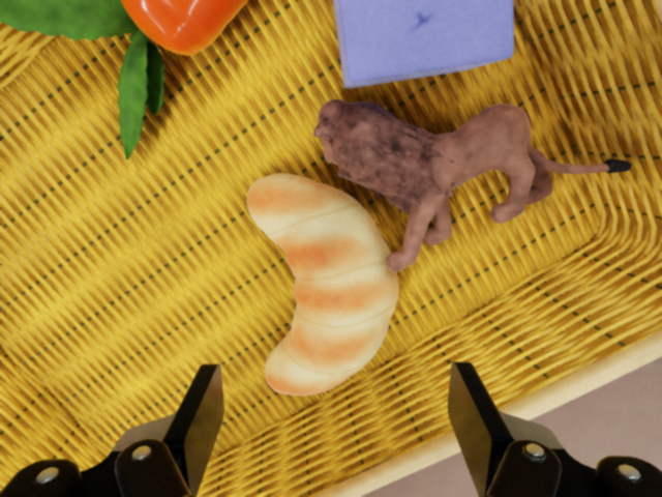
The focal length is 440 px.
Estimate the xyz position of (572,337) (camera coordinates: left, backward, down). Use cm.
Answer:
(-11.6, -21.0, 4.3)

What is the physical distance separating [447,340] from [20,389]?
255mm

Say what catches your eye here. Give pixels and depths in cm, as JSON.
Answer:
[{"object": "croissant", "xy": [348, 331], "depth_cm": 21.4}, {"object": "brown toy animal", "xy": [435, 171], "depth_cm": 19.4}]

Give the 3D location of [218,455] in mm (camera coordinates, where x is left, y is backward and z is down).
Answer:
(74, -286, 135)

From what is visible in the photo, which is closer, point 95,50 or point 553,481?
point 553,481

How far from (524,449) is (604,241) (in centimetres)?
17.4

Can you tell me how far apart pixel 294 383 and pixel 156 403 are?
0.100m

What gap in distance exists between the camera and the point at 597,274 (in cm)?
22.3

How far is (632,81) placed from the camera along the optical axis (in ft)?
0.591

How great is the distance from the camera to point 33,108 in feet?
0.722

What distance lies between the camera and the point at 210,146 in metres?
0.226

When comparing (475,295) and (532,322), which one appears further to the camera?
(475,295)

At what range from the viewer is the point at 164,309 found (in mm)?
253

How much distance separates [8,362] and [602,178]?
348 mm

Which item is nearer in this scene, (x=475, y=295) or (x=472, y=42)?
(x=472, y=42)

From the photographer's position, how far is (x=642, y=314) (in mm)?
199

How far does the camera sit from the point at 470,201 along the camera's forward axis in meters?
0.235

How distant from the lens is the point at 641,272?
0.210 m
